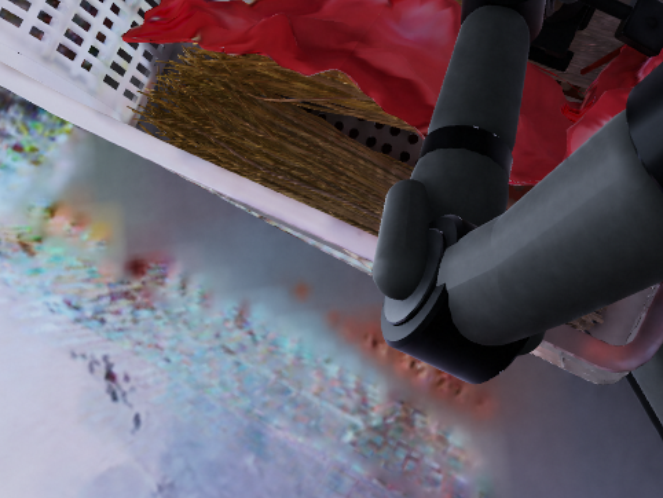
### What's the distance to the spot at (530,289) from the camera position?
0.499m

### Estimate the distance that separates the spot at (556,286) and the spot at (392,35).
0.479m

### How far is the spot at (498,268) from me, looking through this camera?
0.512m

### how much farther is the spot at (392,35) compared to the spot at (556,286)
0.425m

